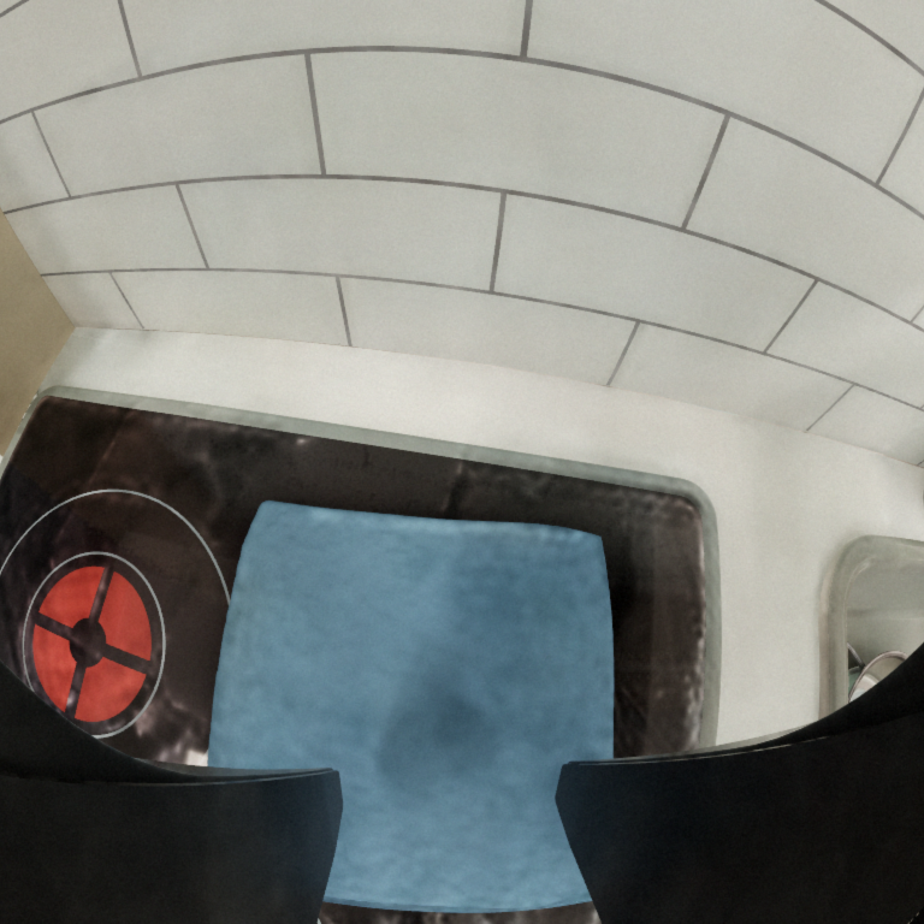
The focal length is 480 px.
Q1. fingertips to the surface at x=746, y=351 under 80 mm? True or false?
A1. false

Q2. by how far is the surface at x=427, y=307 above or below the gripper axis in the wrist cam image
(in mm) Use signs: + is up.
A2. 108

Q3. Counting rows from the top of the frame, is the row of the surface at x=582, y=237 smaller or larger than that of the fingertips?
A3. smaller

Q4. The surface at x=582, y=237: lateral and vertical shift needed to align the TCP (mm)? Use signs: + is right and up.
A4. [39, 124]

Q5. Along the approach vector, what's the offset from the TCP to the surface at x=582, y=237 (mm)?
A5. 50

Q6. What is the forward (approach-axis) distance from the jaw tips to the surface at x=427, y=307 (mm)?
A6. 84

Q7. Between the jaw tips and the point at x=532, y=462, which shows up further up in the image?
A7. the point at x=532, y=462

